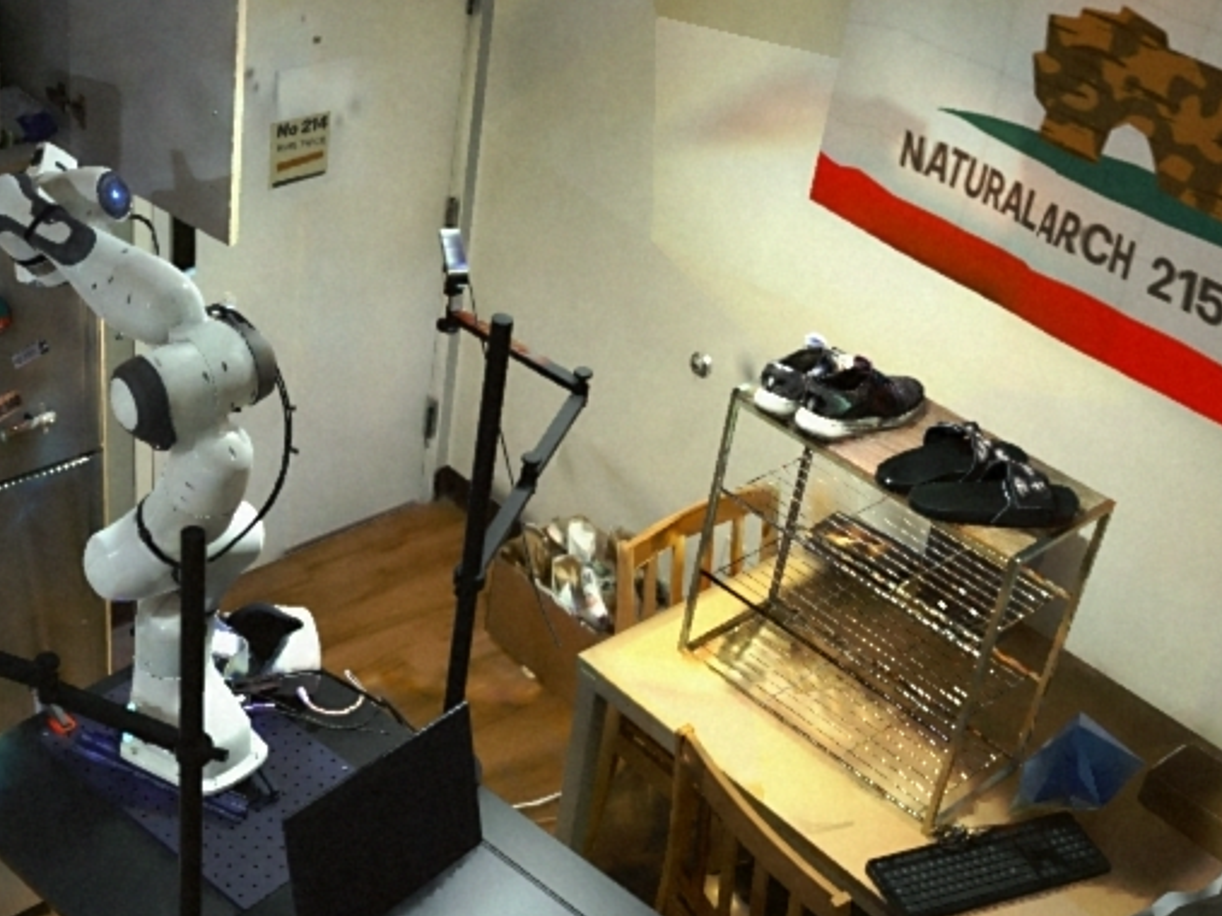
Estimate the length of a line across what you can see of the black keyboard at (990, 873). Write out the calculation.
Real size ≈ 14.7 cm
Edge pixels: (977, 826), (998, 903)
Apparent size = √((998 - 977)² + (903 - 826)²) = 80 px
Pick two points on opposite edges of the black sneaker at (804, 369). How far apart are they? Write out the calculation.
Real size ≈ 17.7 cm
Edge pixels: (759, 409), (830, 347)
Apparent size = √((830 - 759)² + (409 - 347)²) = 94 px
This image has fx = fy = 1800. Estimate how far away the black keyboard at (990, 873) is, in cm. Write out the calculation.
Depth = focal length · real size / apparent size = 1800 · 14.7 / 80 = 330.8 cm
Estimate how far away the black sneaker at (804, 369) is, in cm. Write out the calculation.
Depth = focal length · real size / apparent size = 1800 · 17.7 / 94 = 338.9 cm
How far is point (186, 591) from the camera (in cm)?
198.6
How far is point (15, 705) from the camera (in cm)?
352.2
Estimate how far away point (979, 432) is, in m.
3.14
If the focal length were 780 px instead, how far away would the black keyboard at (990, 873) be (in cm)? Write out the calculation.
Depth = focal length · real size / apparent size = 780 · 14.7 / 80 = 143.3 cm
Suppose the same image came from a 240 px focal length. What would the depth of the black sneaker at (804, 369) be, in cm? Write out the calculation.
Depth = focal length · real size / apparent size = 240 · 17.7 / 94 = 45.2 cm
